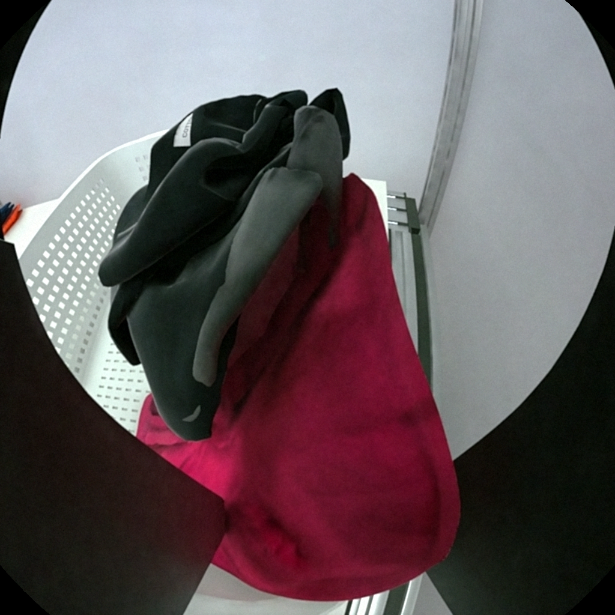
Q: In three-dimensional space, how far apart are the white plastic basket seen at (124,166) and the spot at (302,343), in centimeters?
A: 32.2
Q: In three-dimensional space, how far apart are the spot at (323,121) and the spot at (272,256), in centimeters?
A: 5.1
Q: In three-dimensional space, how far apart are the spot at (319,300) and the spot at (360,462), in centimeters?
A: 5.4
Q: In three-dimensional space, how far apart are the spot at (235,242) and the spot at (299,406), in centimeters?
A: 5.1
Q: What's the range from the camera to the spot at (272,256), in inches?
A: 2.5
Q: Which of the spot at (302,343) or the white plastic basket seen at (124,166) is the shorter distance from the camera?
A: spot at (302,343)
